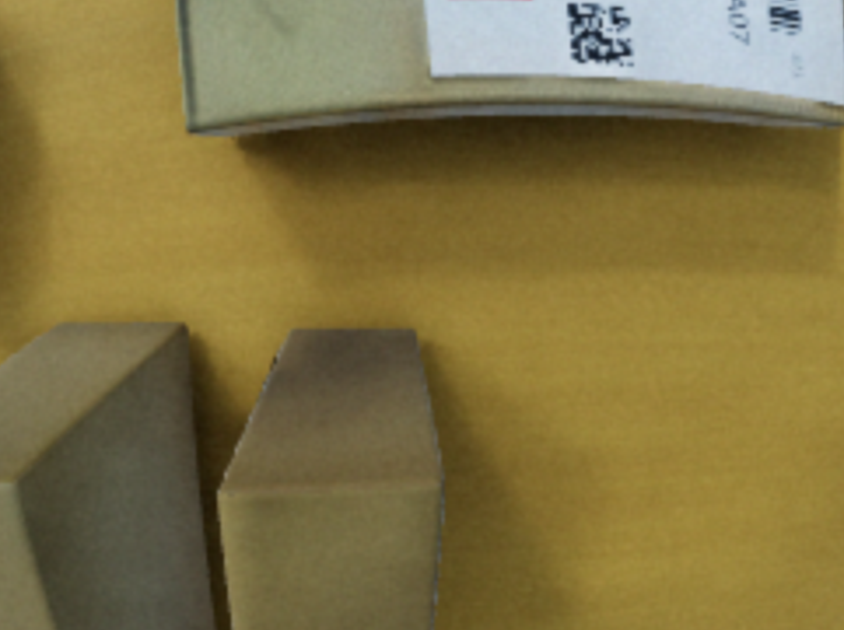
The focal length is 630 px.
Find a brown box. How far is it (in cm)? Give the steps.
Position in the image: (334, 614)
Opposite edges: (227, 593), (436, 593)
Apparent span = 436 − 227 = 209 px
Actual span ≈ 4.2 cm
Depth = focal length × actual span ÷ apparent span = 630 × 4.2 ÷ 209 = 12.7 cm
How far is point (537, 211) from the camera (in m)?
0.20
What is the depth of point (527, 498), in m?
0.24
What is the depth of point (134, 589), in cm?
16.9
